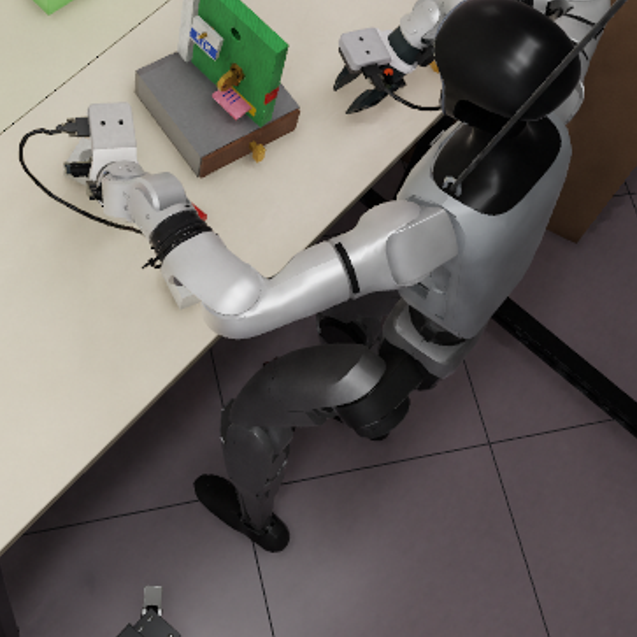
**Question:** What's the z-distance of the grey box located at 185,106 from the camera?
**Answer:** about 5.1 feet

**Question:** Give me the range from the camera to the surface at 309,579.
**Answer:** about 7.1 feet

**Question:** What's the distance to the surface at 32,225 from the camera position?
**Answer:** about 5.0 feet

